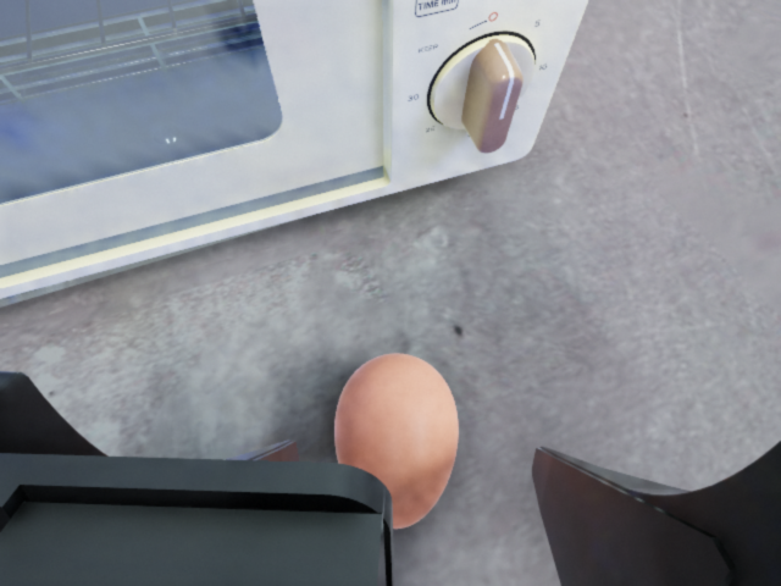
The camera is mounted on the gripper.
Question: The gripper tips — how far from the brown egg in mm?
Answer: 20 mm

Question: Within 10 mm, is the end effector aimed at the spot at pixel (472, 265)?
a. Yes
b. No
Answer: b

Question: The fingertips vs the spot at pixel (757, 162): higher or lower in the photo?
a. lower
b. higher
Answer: a

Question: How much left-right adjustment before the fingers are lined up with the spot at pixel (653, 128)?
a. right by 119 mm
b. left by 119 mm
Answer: a

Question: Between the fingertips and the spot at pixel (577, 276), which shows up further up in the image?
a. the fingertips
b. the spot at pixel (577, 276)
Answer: b

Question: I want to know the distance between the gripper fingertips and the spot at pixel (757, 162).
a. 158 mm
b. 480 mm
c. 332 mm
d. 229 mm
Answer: d

